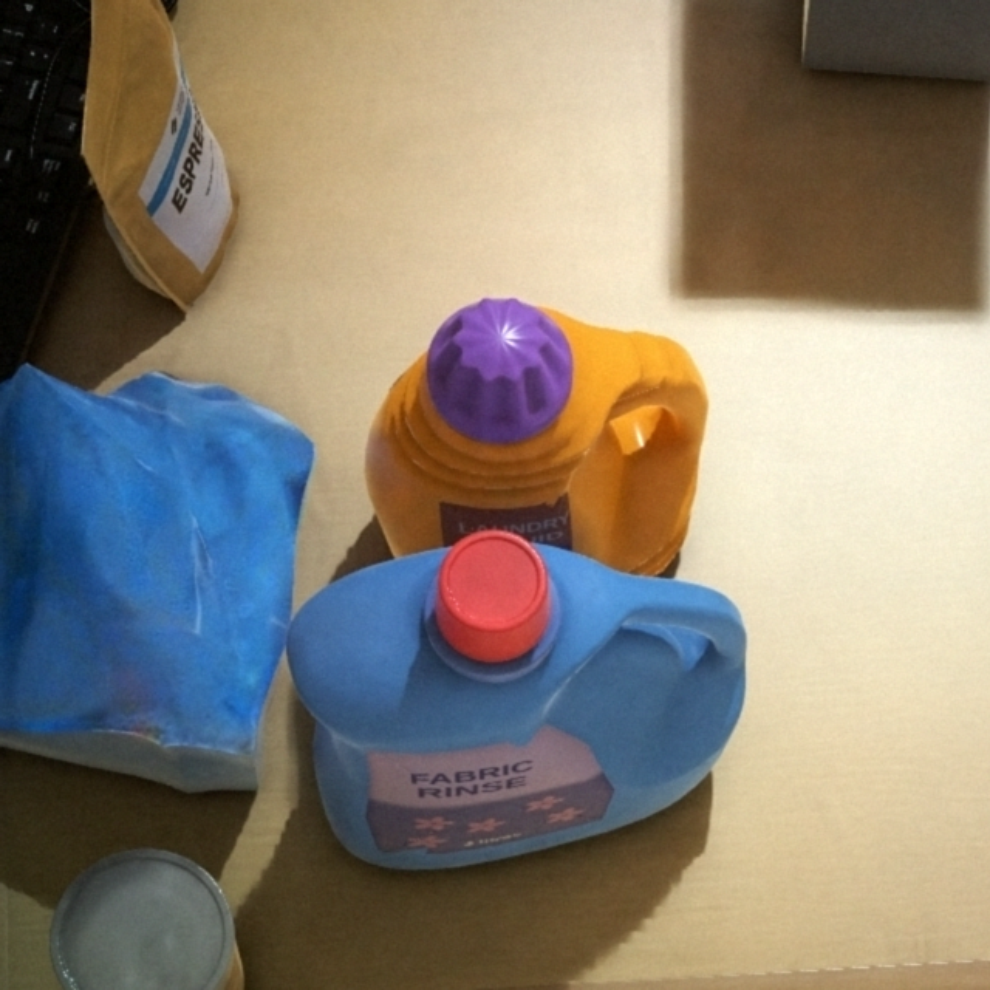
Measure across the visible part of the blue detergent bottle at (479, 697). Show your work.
True size ≈ 22.5 cm
Edge pixels: (314, 738), (745, 632)
Size in pixels = √((745 - 314)² + (738 - 632)²) = 444 px
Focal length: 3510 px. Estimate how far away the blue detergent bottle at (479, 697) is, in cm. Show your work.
Distance from the camera = focal length · true size / size in pixels = 3510 · 22.5 / 444 = 177.9 cm
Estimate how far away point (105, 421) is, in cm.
181.8
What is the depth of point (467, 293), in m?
1.996
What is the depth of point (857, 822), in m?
1.902
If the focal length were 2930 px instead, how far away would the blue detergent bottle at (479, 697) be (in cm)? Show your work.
Distance from the camera = focal length · true size / size in pixels = 2930 · 22.5 / 444 = 148.5 cm
